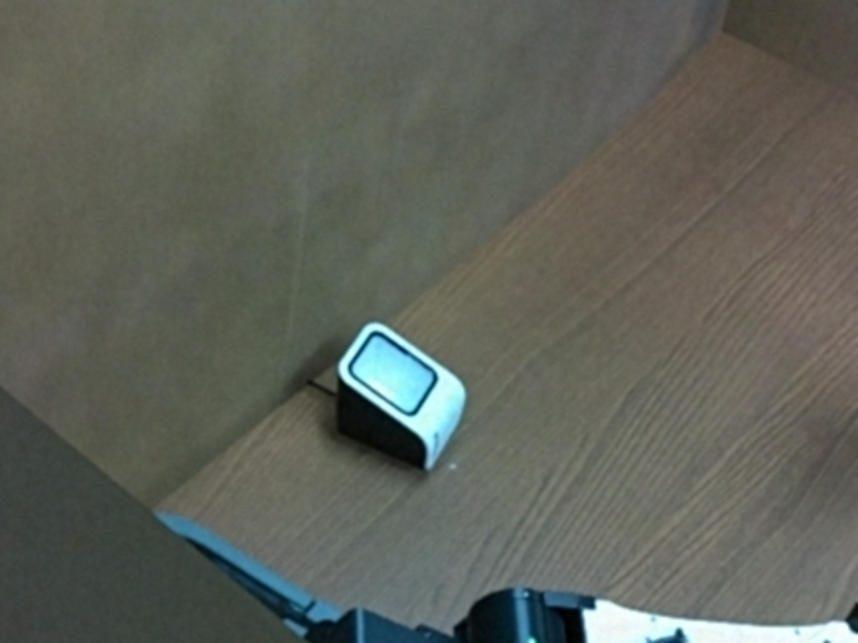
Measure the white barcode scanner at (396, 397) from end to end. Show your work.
Actual size ≈ 10.2 cm
Edge pixels: (367, 445), (422, 355)
Apparent size = √((422 - 367)² + (445 - 355)²) = 105 px
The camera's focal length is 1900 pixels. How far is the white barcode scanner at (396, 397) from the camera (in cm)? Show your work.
Depth = focal length · actual size / apparent size = 1900 · 10.2 / 105 = 184.6 cm
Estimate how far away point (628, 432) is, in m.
1.895
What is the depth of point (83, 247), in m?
1.460
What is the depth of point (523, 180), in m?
2.059
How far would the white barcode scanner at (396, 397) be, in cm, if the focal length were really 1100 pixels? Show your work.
Depth = focal length · actual size / apparent size = 1100 · 10.2 / 105 = 106.9 cm
